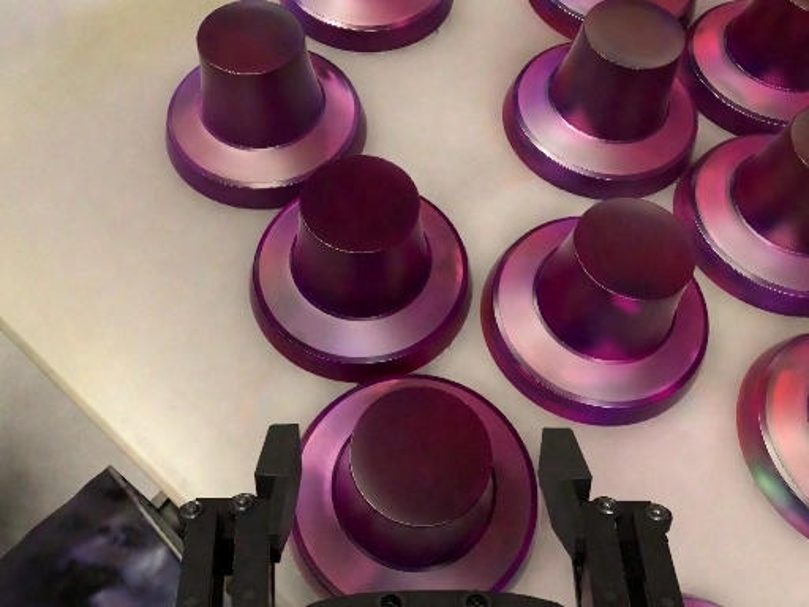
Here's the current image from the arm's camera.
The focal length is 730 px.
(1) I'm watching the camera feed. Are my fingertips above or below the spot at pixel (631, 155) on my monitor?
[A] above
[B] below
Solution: [B] below
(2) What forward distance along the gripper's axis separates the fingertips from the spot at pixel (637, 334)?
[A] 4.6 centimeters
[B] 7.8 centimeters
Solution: [A] 4.6 centimeters
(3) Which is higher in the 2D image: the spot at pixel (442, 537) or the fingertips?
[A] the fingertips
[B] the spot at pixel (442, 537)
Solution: [A] the fingertips
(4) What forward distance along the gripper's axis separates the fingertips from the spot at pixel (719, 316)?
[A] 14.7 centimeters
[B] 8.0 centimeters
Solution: [B] 8.0 centimeters
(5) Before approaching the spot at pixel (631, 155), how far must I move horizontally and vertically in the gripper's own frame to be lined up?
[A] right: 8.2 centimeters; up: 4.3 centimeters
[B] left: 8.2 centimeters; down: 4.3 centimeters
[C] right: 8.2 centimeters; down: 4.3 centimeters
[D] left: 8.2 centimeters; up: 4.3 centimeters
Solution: [A] right: 8.2 centimeters; up: 4.3 centimeters
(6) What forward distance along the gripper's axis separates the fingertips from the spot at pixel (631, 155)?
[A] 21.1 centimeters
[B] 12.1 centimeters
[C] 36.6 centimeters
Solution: [B] 12.1 centimeters
